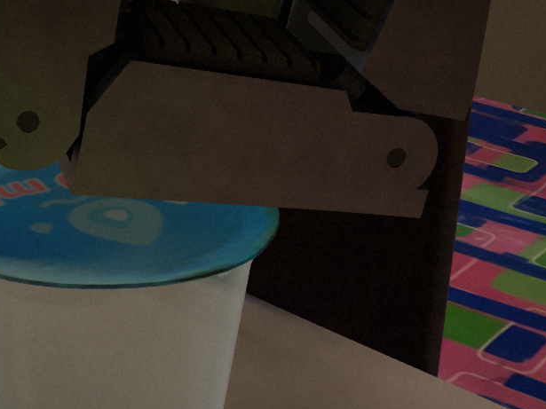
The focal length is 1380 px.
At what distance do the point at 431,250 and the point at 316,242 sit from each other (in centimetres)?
5.4

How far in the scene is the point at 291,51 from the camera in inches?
7.36

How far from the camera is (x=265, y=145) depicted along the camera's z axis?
185 millimetres

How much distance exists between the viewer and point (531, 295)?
2205mm

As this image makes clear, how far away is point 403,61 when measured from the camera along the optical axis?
0.19 metres

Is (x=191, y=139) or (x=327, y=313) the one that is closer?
(x=191, y=139)

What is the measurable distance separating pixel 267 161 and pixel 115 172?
0.82 inches

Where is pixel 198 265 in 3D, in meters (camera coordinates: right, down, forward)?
(-0.014, 0.011, 0.254)

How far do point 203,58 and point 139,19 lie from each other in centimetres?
1.1

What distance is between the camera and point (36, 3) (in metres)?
0.17

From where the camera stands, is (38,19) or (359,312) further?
(359,312)

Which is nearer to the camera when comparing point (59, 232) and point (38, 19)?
point (38, 19)

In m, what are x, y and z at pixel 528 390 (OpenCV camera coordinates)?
(0.357, 0.261, 1.939)

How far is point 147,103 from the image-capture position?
0.580ft

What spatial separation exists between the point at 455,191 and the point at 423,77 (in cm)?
45.0

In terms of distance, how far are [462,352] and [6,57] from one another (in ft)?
6.22

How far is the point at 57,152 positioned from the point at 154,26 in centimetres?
2.1

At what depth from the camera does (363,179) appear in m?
0.19

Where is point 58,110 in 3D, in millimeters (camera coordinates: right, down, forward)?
(-27, -12, 173)

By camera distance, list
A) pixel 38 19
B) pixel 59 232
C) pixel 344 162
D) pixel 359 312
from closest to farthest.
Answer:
pixel 38 19 < pixel 344 162 < pixel 59 232 < pixel 359 312

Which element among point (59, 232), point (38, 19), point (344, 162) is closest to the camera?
point (38, 19)

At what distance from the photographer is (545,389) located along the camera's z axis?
1944 mm

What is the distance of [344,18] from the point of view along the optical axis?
18.8 centimetres
